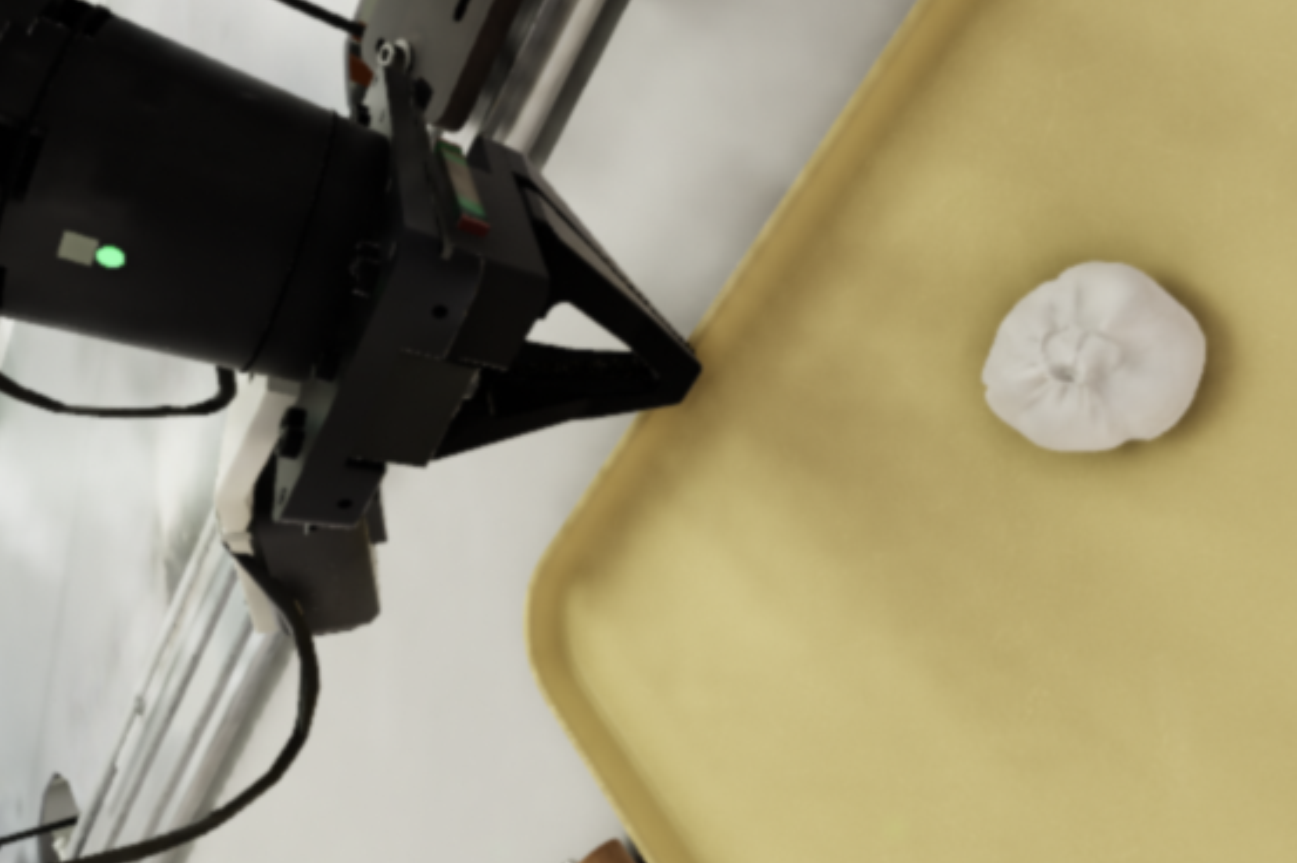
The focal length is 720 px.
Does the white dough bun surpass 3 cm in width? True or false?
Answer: true
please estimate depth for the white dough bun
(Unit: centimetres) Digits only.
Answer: 14.3
